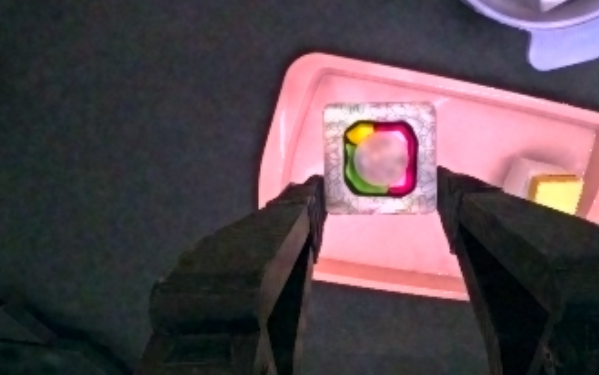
Operator: Checking: how far is the white sushi slice at pixel x=381, y=175 from my camera right now? (in cm)
Robot: 13.7
Operator: Checking: how far is point x=274, y=270 from my camera right now? (in cm)
Robot: 8.5
Operator: Checking: how far is point x=574, y=230 from my camera right now? (in cm)
Robot: 7.9
Operator: Checking: how far is point x=60, y=286 from my camera right now? (in cm)
Robot: 31.8
Operator: Checking: how far is point x=88, y=33 from my camera right now? (in cm)
Robot: 23.9
Operator: Checking: how far is point x=383, y=164 from my camera right now? (in cm)
Robot: 13.7
Operator: What's the distance between point x=574, y=230 and point x=583, y=90? (in cm)
Robot: 20.6
